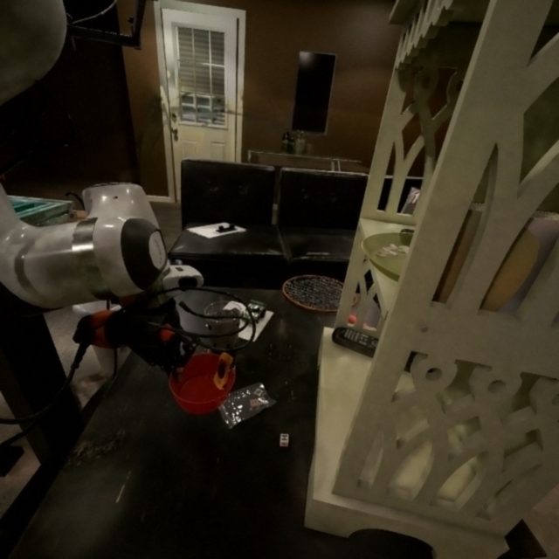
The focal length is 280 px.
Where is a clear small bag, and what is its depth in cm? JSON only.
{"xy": [244, 402], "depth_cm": 60.5}
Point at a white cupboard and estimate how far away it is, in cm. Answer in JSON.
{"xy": [485, 457], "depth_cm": 32.5}
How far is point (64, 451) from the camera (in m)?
0.708
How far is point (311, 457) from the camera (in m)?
0.530
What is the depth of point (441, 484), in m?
0.349
